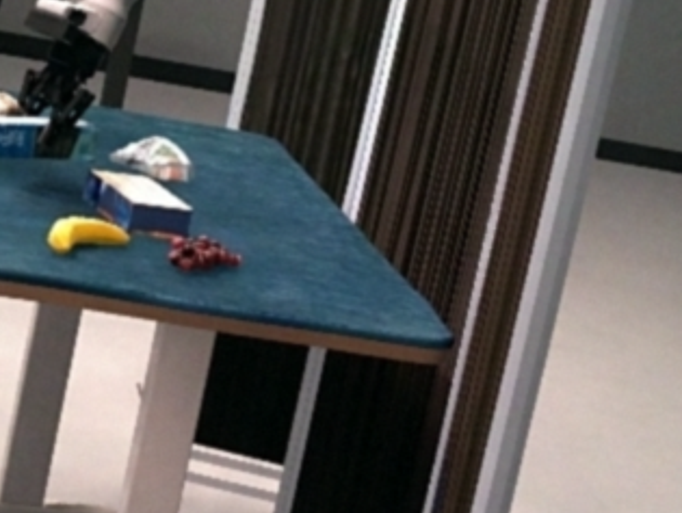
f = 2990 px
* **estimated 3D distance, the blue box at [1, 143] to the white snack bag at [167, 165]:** 2.0 ft
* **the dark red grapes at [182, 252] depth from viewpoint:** 14.0 ft
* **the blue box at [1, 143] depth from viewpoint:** 14.1 ft
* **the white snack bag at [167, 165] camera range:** 16.0 ft
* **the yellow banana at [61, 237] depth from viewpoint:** 13.7 ft
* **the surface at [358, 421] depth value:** 16.4 ft
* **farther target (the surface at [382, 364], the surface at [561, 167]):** the surface at [382, 364]
